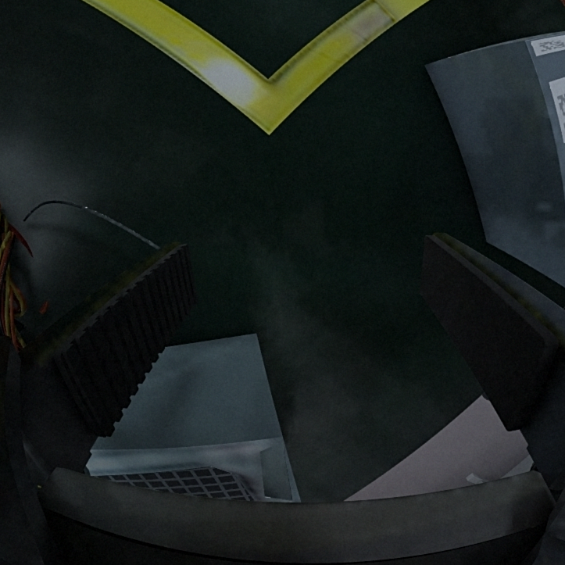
Estimate the distance from the camera to the grey power supply at pixel 563,173.
0.103 metres
Which of these two is further from the camera: point 413,313, point 370,135?
Point 413,313
What's the length of the vector from the grey power supply at pixel 563,173 to point 413,313?
0.153 metres
Along the viewing direction, how far away is point 340,134?
0.171 metres
